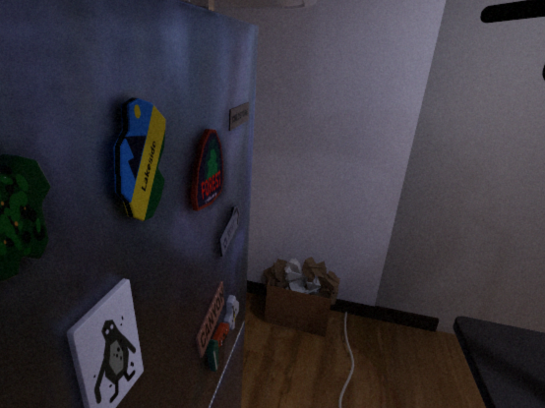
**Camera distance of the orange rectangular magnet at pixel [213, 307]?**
roughly 41.9 cm

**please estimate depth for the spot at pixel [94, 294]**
roughly 19.4 cm

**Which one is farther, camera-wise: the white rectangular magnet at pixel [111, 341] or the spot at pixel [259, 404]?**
the spot at pixel [259, 404]

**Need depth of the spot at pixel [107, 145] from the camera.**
roughly 18.8 cm

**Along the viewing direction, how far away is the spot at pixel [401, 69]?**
roughly 187.3 cm

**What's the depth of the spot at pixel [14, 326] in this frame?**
roughly 14.2 cm

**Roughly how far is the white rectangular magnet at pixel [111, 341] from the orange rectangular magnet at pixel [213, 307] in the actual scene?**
roughly 21.7 cm

